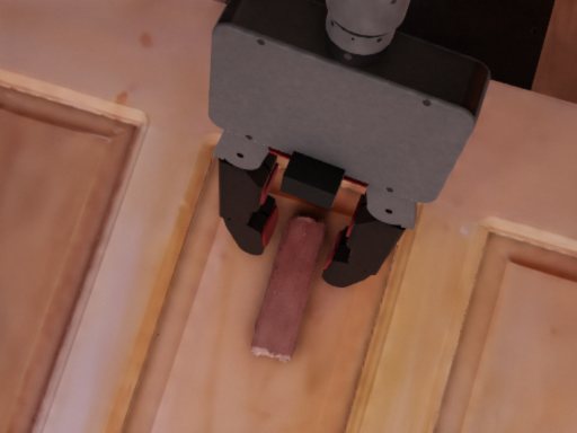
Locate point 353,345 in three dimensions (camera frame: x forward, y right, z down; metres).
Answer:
(0.792, 0.061, 0.120)

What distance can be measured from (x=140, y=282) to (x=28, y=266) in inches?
4.33

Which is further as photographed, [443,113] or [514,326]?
[514,326]

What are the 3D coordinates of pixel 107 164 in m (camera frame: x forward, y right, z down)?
(0.826, -0.176, -0.051)

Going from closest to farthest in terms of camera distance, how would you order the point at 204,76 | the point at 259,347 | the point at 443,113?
the point at 443,113, the point at 259,347, the point at 204,76

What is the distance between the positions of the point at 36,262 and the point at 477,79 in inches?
18.48

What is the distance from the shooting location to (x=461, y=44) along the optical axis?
1368mm

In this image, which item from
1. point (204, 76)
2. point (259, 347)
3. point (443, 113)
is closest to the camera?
point (443, 113)

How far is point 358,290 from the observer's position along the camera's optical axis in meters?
0.798

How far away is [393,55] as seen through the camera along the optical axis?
1.740 ft

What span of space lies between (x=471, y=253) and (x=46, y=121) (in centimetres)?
42.9

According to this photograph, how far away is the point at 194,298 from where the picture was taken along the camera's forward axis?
2.619ft

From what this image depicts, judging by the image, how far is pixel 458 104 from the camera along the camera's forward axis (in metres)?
0.518

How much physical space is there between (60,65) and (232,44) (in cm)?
34.8

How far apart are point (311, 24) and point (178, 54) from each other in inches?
12.65

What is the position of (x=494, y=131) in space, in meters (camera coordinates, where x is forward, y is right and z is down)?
(0.811, 0.196, -0.081)

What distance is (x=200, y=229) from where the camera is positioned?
0.815 meters

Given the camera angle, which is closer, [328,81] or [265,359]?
[328,81]

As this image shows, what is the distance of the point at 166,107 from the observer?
0.821 meters

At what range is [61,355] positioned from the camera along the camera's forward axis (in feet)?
2.580

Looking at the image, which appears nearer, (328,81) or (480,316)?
(328,81)

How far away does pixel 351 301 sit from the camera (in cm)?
79.5

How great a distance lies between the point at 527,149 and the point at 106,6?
43.4 cm
